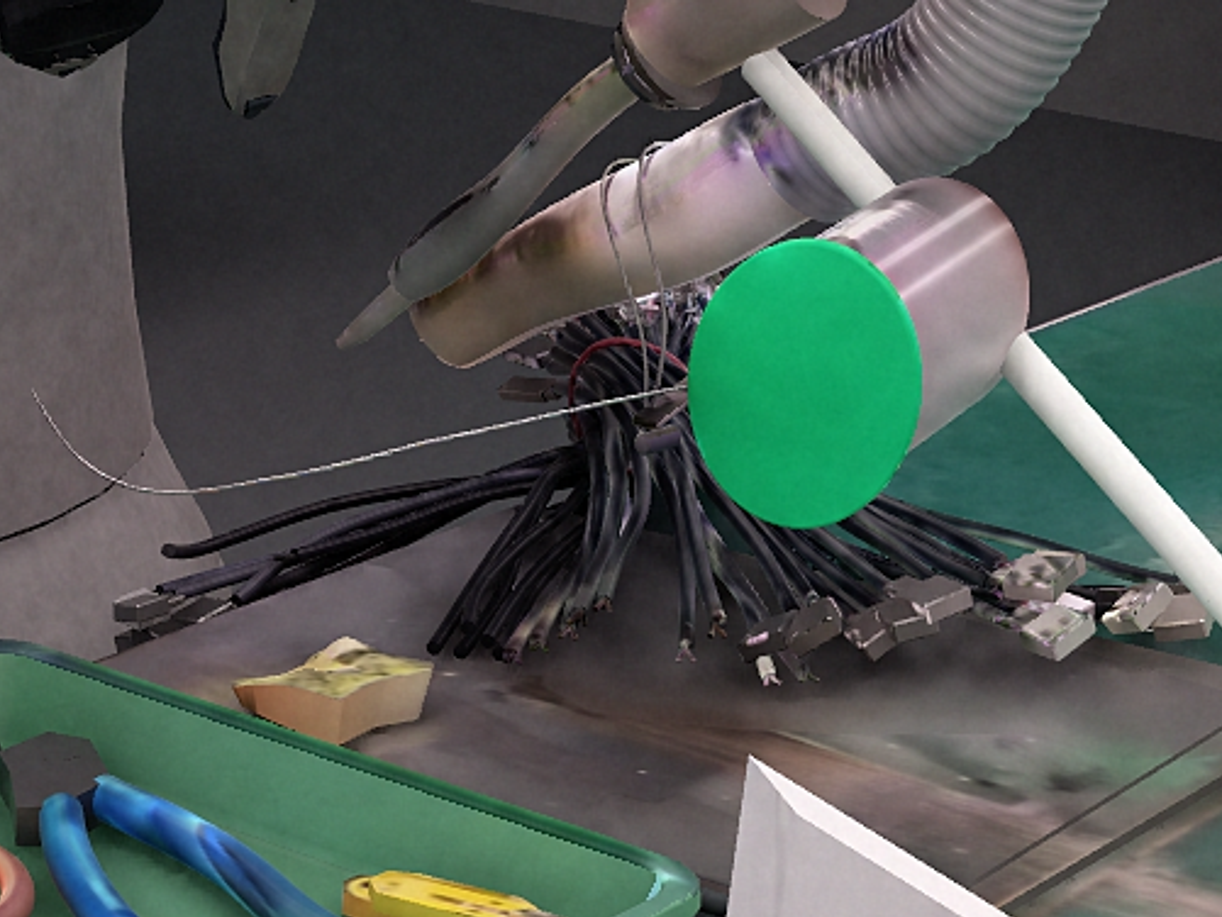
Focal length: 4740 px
The yellow cutter lies at roughly 40.2 inches from the camera.
Relative to the camera, the stained white pipe sits at a depth of 44.4 inches.
The metallic cylinder located at (879, 349) sits 39.5 inches from the camera.
At its longest, the metallic cylinder located at (879, 349) measures roughly 3.4 inches.
Measured in 3D, the distance from the yellow cutter located at (401, 908) to the yellow sponge located at (337, 693) is 4.4 inches.
